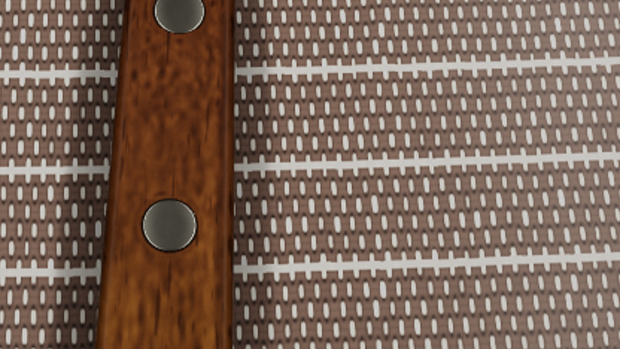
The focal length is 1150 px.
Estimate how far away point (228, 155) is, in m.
0.13
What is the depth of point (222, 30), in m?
0.13
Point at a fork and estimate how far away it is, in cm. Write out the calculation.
Pixel: (166, 87)
Edges: (106, 205), (233, 210)
Span in pixels = sqrt((233 - 106)^2 + (210 - 205)^2) = 127 px
True span ≈ 1.4 cm
Depth = focal length * true span / span in pixels = 1150 * 1.4 / 127 = 12.7 cm
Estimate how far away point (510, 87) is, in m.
0.14
